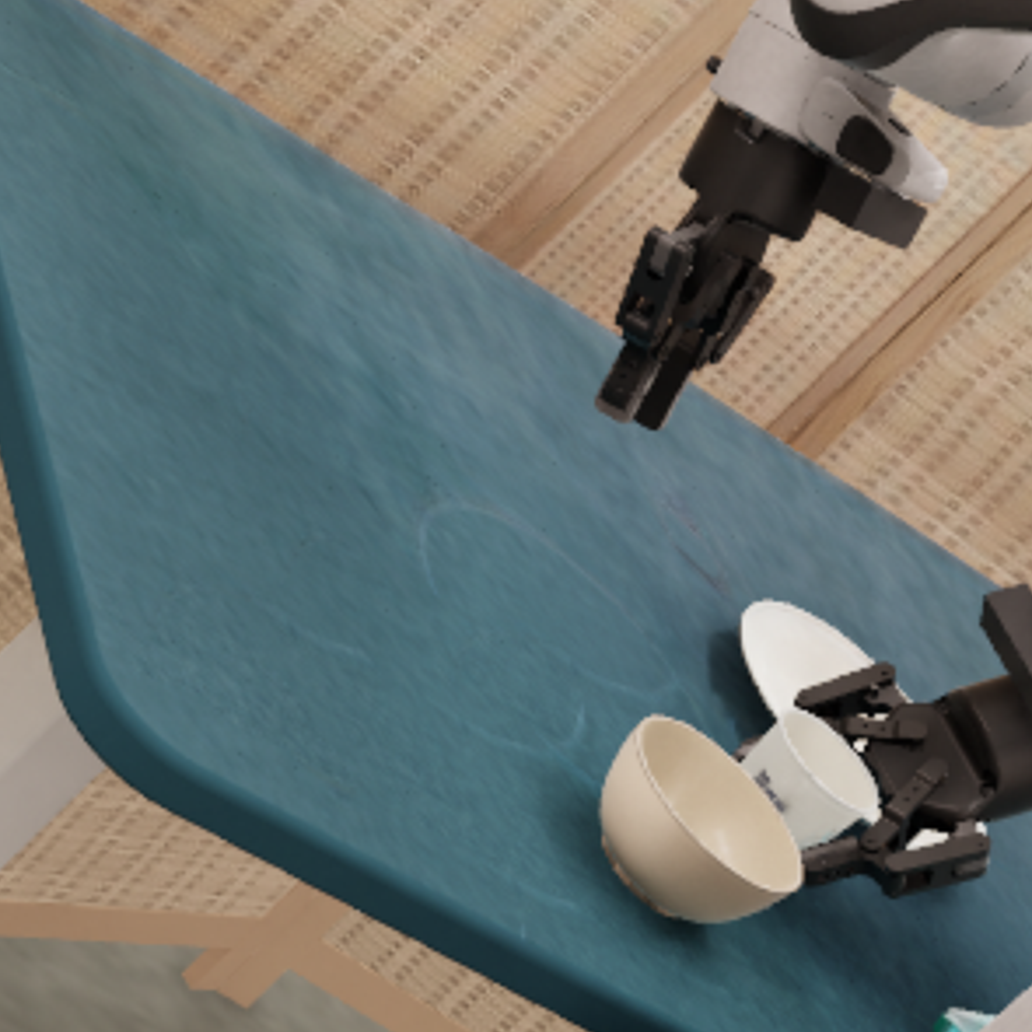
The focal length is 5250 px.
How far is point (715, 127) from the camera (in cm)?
273.7
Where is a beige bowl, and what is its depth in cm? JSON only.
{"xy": [676, 823], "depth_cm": 263.0}
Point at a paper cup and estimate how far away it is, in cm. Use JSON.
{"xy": [795, 785], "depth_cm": 274.1}
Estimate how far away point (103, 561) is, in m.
2.476
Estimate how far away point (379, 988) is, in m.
3.949
